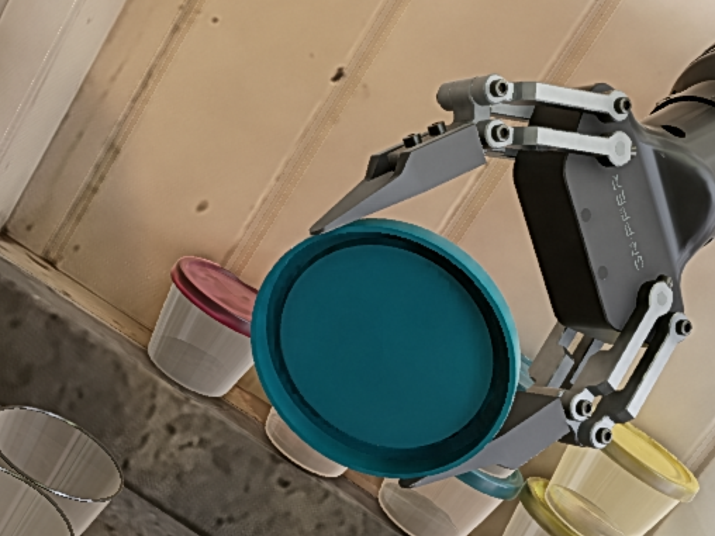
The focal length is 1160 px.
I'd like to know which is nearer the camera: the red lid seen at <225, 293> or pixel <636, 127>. pixel <636, 127>
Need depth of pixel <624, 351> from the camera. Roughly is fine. about 0.37 m
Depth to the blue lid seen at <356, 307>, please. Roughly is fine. about 0.34 m
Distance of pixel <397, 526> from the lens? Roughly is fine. about 0.70 m
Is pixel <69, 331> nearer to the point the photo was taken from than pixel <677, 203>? no
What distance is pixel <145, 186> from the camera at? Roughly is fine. about 0.74 m
